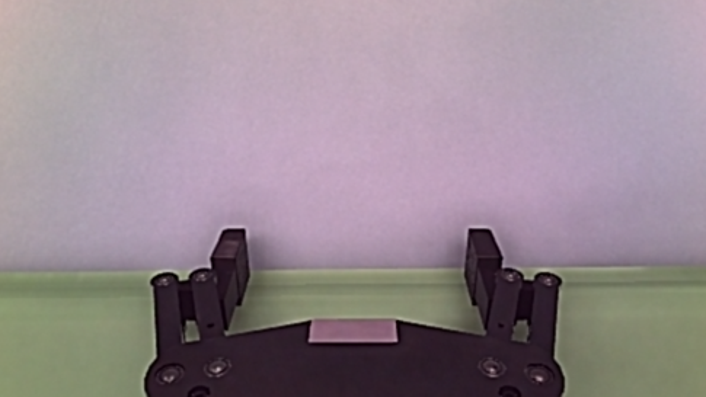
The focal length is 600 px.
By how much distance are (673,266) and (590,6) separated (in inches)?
3.81

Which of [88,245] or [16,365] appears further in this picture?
[88,245]

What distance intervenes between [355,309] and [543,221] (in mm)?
72

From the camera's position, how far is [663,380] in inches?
7.25

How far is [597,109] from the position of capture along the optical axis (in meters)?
0.212

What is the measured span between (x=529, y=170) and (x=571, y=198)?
0.68 inches

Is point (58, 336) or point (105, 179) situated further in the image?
point (105, 179)

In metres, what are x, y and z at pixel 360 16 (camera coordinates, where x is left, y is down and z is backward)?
(-0.003, -0.066, -0.218)

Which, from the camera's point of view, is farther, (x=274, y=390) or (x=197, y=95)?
(x=197, y=95)

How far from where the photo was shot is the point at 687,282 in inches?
7.68

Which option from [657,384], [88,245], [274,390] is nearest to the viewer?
[274,390]

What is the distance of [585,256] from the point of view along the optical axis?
0.673ft

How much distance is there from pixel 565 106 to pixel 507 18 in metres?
0.038

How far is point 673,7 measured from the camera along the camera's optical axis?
217 millimetres

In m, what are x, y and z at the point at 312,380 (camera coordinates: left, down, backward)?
(0.009, 0.039, -0.128)

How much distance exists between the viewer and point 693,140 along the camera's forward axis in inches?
8.29

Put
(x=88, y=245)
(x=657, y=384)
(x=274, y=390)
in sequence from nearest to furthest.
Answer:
(x=274, y=390) → (x=657, y=384) → (x=88, y=245)

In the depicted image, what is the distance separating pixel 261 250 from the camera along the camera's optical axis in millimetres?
206

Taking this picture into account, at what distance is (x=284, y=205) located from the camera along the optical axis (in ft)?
0.684

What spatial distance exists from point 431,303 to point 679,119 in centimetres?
11.1

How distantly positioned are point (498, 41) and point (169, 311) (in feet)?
0.475

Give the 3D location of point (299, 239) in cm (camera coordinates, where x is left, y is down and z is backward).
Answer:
(1.8, 1.4, -20.7)

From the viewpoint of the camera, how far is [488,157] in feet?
0.690
